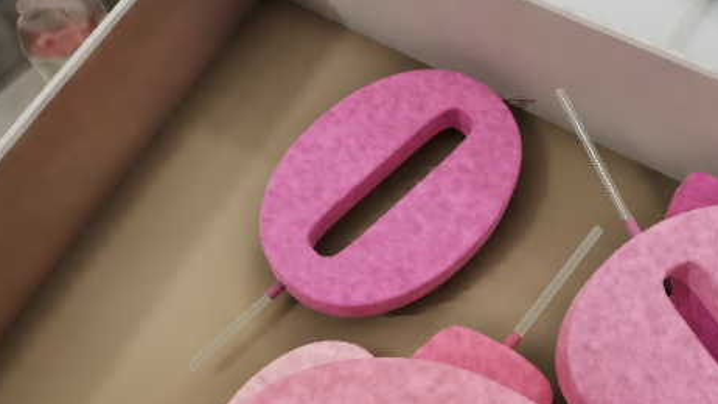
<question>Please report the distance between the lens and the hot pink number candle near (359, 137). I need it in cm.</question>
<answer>about 18.4 cm</answer>
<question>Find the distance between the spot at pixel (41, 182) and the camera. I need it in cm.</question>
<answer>about 16.5 cm</answer>
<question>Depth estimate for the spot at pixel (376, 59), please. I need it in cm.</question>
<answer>about 20.7 cm</answer>
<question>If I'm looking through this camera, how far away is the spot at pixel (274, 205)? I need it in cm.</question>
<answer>about 17.7 cm</answer>
